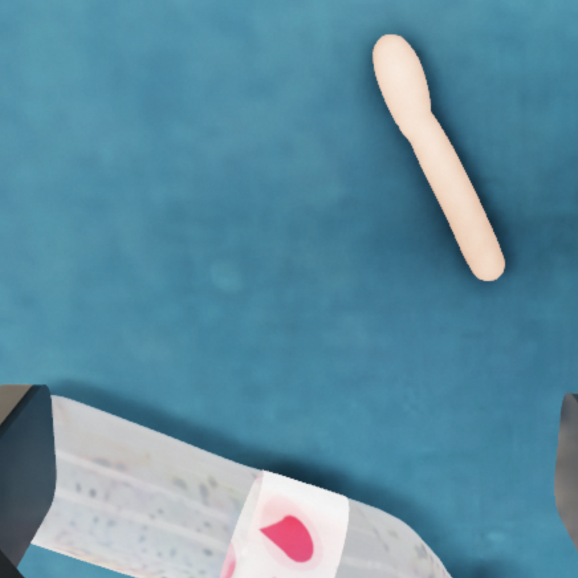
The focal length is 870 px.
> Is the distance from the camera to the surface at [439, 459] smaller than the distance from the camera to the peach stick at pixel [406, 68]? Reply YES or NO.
NO
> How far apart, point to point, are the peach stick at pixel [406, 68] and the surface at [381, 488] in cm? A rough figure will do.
19 cm
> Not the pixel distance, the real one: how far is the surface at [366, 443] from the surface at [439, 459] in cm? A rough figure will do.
3 cm
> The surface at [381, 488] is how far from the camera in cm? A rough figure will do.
41 cm
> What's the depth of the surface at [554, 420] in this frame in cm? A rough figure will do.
39 cm
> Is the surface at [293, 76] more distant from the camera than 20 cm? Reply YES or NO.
YES
